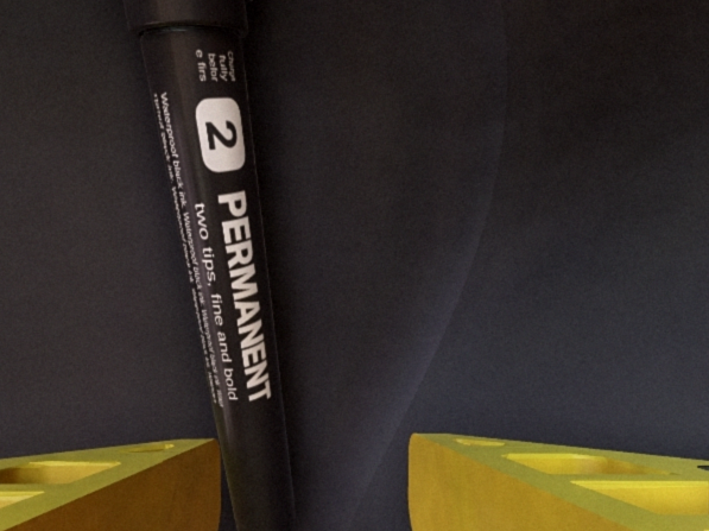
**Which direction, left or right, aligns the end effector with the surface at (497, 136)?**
Right.

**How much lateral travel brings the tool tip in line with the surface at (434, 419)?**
1.0 inches to the right.

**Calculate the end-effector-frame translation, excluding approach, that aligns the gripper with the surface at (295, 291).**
0.2 inches to the left, 1.2 inches up.

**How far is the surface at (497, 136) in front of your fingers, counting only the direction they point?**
Approx. 0.4 inches.

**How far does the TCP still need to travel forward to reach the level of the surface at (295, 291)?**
Approx. 0.4 inches.

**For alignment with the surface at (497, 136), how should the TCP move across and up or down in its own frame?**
1.3 inches to the right, 2.3 inches up.

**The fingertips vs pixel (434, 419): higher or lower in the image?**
Lower.

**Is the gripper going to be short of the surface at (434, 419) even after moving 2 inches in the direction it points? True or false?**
False.

